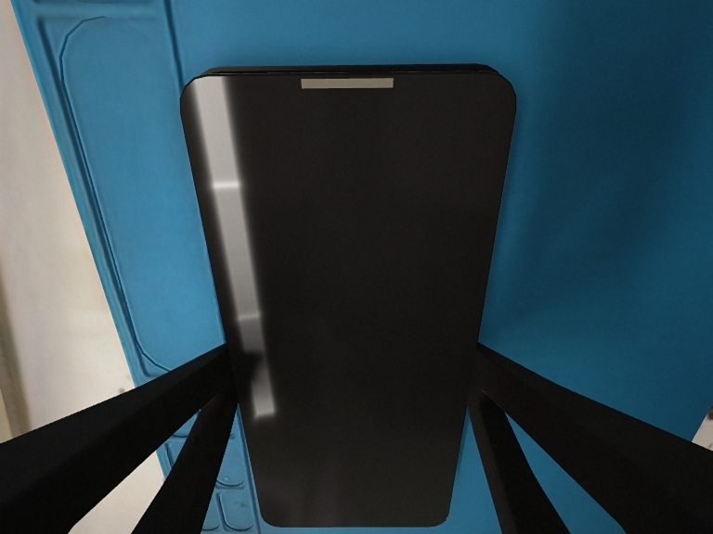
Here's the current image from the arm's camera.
Query: How far apart are the black phone screen at x=341, y=300 and pixel x=244, y=493 in real space, point to point?
Result: It's about 4.4 inches.
Query: Distance, pixel x=639, y=407 to pixel x=575, y=143?
Result: Best guess: 3.9 inches.
Query: the depth at pixel x=575, y=143?
Result: 3.4 inches.
Query: Does pixel x=639, y=407 or pixel x=665, y=69 sit farther from the camera?
Result: Probably pixel x=639, y=407.
Query: depth check: pixel x=244, y=493 vs pixel x=666, y=4, which is farther
Result: Pixel x=244, y=493 sits farther back.
Query: Find the depth of the black phone screen at x=341, y=300.
Result: The black phone screen at x=341, y=300 sits about 3.4 inches away.
